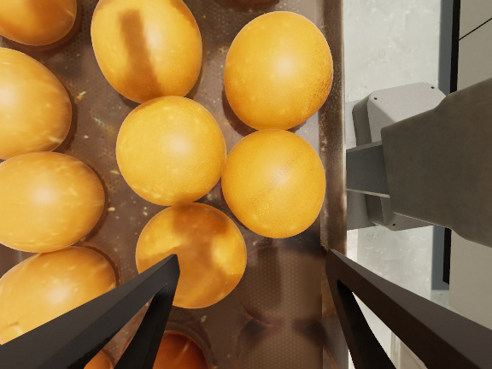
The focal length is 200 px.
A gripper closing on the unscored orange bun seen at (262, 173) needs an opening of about 8.8 cm.
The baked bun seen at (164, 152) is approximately 9.3 cm in width.
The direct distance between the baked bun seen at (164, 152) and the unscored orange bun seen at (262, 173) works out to 7.8 cm.
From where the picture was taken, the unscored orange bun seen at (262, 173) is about 15.2 cm away.
